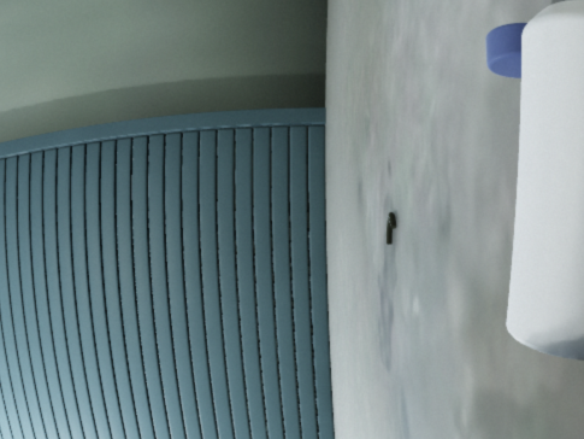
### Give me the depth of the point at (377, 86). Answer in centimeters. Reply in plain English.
The point at (377, 86) appears at a camera distance of 63.2 cm.

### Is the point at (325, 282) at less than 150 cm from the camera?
nope

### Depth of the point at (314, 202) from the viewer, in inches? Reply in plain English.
Looking through the camera, the point at (314, 202) is about 79.7 in away.

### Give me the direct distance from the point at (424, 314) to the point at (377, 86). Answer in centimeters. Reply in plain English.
The point at (377, 86) lies at a distance from the point at (424, 314) of about 36.9 cm.

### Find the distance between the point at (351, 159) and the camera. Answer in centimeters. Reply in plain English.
The point at (351, 159) lies at roughly 98.0 cm from the camera.

